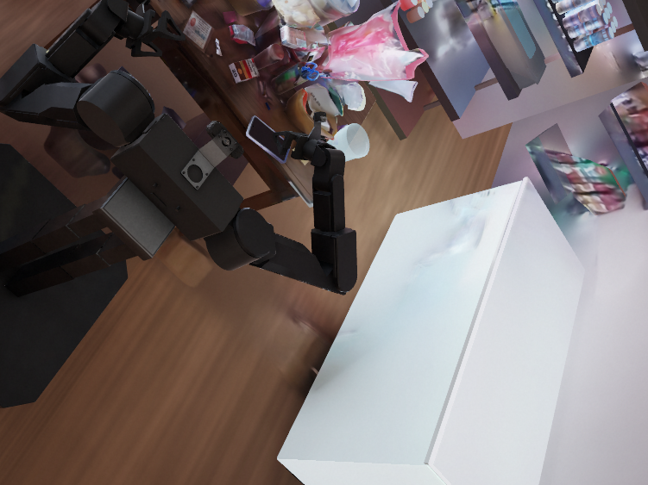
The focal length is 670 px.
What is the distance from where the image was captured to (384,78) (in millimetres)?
2212

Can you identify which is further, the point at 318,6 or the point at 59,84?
the point at 318,6

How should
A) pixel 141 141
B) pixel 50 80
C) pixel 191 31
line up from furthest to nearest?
pixel 191 31, pixel 50 80, pixel 141 141

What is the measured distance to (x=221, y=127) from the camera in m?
1.464

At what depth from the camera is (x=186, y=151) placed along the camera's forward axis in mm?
1441

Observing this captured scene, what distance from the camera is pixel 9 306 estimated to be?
6.338ft

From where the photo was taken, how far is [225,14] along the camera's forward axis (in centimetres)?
209.0

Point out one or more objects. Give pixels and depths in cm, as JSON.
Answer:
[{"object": "printed paper flyer", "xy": [198, 34], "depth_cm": 199.8}]

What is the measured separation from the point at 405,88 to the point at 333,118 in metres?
0.266

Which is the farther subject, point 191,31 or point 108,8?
point 191,31

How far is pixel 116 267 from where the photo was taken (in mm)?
2197

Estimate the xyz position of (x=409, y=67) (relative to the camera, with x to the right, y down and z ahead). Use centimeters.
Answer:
(28.5, -58.4, 223.7)

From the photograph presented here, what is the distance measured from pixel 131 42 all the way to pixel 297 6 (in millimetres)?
659

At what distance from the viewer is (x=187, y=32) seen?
1968 mm

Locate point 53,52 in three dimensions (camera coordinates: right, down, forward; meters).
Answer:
(-0.618, -0.434, 1.540)

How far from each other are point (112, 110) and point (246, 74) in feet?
2.635

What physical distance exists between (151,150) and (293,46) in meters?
0.848

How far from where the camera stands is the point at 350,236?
1785 millimetres
